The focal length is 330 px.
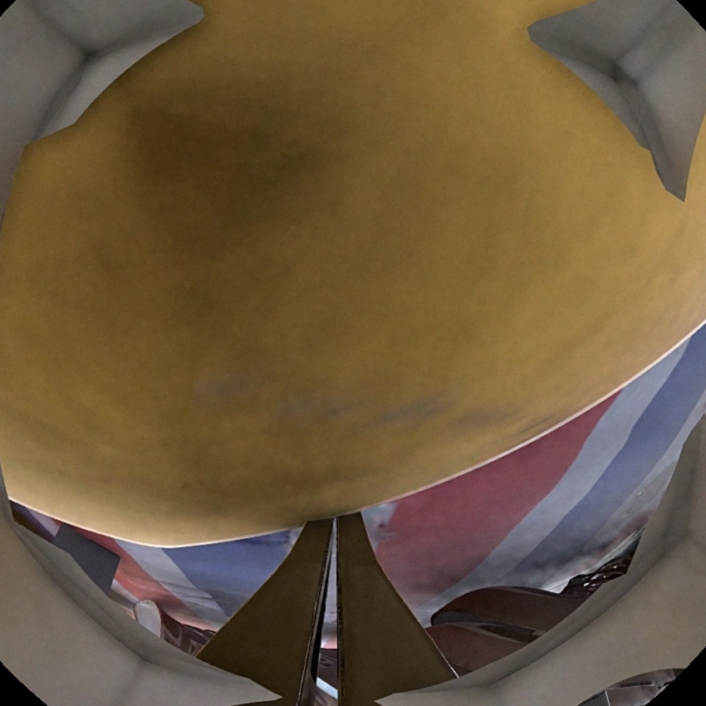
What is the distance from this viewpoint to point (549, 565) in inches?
7.83

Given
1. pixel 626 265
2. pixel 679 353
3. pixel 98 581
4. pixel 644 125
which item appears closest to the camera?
pixel 644 125

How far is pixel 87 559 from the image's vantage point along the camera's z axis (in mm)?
142

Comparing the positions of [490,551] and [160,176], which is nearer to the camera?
[160,176]

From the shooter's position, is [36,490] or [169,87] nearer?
[169,87]

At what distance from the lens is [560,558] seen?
19.4 cm

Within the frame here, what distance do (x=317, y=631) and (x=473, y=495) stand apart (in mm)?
78

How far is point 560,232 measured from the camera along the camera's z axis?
0.025 meters

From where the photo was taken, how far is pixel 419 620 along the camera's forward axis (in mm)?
260

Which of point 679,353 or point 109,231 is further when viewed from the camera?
point 679,353

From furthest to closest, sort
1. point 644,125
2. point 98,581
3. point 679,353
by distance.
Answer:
point 98,581
point 679,353
point 644,125

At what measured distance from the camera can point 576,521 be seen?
0.499ft

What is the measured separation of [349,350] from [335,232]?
0.013 m

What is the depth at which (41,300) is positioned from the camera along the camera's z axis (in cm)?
1.9

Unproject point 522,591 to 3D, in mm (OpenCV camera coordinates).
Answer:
(92, 131, 128)

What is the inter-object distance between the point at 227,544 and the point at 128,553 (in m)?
0.105

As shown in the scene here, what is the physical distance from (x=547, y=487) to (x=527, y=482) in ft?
0.056

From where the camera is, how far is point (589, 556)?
0.221 metres

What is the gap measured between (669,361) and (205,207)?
0.495ft

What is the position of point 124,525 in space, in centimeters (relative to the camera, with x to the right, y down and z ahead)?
(-6.6, 5.2, 7.0)

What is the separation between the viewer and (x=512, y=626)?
0.583 feet

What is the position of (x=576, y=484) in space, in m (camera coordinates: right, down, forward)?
(0.107, 0.064, 0.123)

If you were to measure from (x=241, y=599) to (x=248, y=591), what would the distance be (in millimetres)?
34
